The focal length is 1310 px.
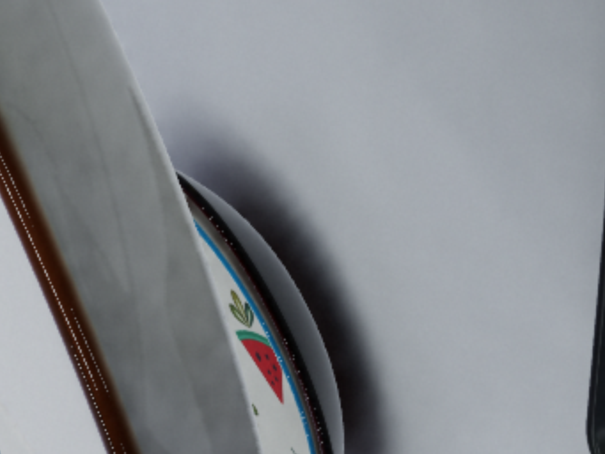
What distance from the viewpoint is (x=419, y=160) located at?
17.82 inches

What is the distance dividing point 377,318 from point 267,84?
10.6 cm

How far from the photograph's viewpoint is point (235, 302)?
1.912 ft

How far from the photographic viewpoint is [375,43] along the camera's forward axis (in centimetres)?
44.8

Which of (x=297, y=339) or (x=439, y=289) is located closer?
(x=439, y=289)

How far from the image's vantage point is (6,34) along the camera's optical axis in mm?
97

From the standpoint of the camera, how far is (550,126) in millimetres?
380

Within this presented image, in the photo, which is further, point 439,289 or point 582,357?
point 439,289

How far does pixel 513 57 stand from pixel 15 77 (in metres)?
0.300

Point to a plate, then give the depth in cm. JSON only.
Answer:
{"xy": [220, 215], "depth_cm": 54.6}

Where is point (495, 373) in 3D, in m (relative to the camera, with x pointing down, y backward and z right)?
(0.052, -0.464, 0.069)

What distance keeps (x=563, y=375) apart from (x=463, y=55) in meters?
0.110

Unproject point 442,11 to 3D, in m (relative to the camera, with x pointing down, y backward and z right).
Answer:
(-0.067, -0.405, 0.044)

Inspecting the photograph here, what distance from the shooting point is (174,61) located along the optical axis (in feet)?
2.005

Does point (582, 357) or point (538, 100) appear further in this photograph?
point (582, 357)

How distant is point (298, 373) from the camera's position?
1.737ft

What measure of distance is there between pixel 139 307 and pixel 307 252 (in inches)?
18.22

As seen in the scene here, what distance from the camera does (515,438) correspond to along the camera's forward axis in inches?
18.54
